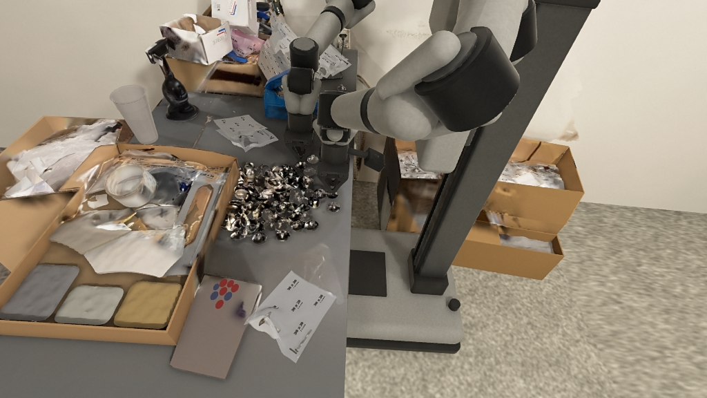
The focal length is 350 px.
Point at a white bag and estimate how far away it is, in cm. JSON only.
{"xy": [286, 310], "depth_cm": 62.6}
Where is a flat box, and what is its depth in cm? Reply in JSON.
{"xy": [222, 317], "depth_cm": 60.9}
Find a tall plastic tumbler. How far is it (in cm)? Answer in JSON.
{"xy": [135, 106], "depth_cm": 82.3}
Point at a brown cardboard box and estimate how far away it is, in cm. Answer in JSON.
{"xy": [94, 333], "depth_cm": 54.8}
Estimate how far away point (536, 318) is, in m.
1.51
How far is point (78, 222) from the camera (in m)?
0.66
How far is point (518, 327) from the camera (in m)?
1.47
